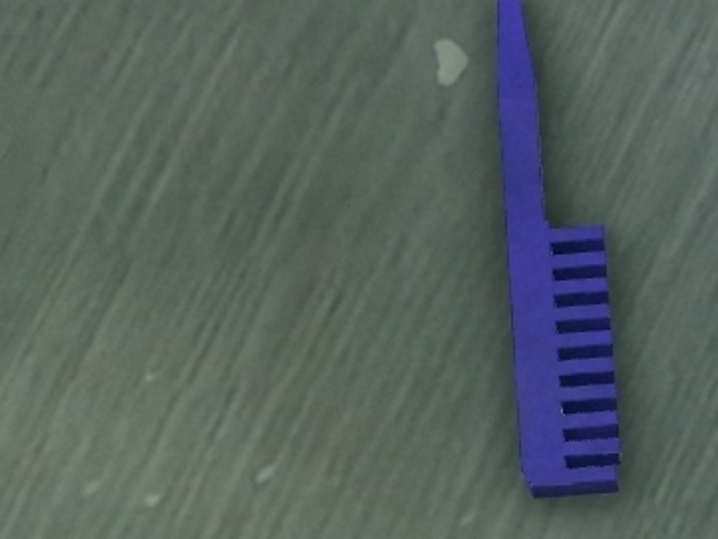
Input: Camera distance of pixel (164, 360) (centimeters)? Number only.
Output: 84.6
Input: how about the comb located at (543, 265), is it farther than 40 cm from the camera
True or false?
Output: true
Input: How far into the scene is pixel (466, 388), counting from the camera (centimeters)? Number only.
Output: 83.7
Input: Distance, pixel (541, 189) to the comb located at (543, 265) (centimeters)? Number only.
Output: 1.8
